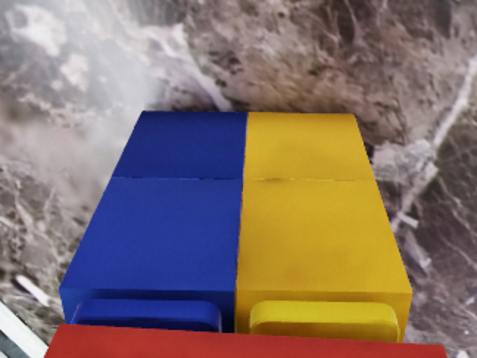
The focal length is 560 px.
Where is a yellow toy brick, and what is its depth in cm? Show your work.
Position in the image: (277, 139)
Edges: (245, 145), (364, 147)
Span in the image = sqrt((364 - 245)^2 + (147 - 145)^2) = 119 px
True span ≈ 3.2 cm
Distance = focal length * true span / span in the image = 560 * 3.2 / 119 = 15.1 cm
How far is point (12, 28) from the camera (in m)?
0.156
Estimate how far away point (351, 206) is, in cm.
12.4
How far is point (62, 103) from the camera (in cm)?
16.7
